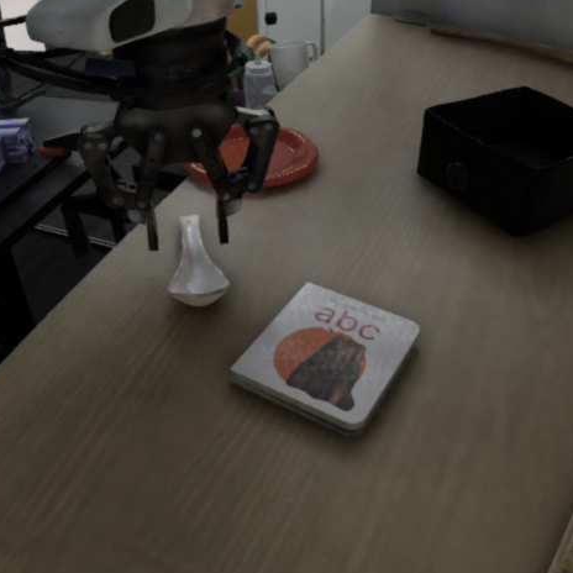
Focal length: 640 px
What is the depth value of the alphabet booklet seen at (338, 347)? The alphabet booklet seen at (338, 347) has a depth from the camera of 40.6 centimeters.
Is the black box seen at (548, 156) located more distant from the camera compared to the white spoon seen at (205, 277)? yes
Depth of the surface at (299, 45) from the viewer? The distance from the camera to the surface at (299, 45) is 107.5 centimeters.
Does the gap between the lens and the surface at (451, 108) exceed 92 centimeters? no
What's the distance to the surface at (341, 434) from the camera position? The distance from the camera to the surface at (341, 434) is 36.9 centimeters.
How far is the alphabet booklet seen at (338, 347) away from the black box seen at (548, 156)? The alphabet booklet seen at (338, 347) and the black box seen at (548, 156) are 38.4 centimeters apart.
Which one is less deep in the scene, the surface at (345, 393) or the surface at (456, 283)? In this photo, of the surface at (345, 393) and the surface at (456, 283), the one closer to the camera is the surface at (345, 393).
Compute the norm of the vector from the white spoon seen at (205, 277) to the surface at (299, 45). The distance separating the white spoon seen at (205, 277) and the surface at (299, 45) is roughly 73.8 centimeters.
